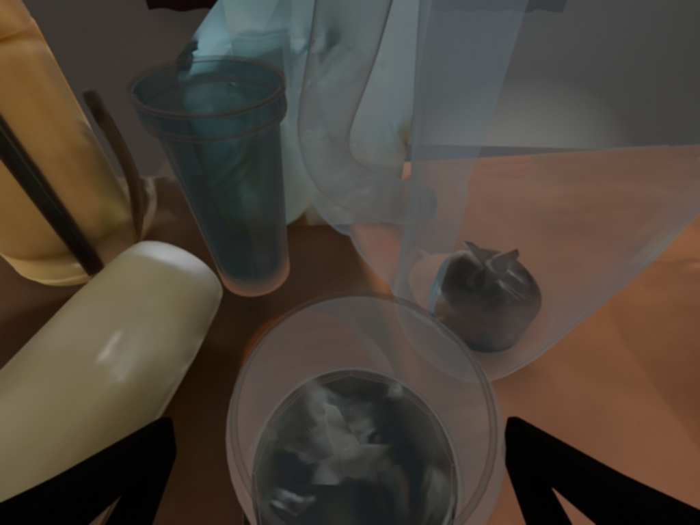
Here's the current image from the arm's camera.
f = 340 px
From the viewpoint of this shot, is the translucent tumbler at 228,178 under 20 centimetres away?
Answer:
Yes
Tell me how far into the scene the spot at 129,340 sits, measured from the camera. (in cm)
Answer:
15.2 centimetres
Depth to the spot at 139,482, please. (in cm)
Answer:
8.8 centimetres
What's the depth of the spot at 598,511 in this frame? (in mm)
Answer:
69 millimetres
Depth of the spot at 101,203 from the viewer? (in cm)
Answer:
22.6 centimetres
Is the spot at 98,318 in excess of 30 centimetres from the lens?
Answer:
No
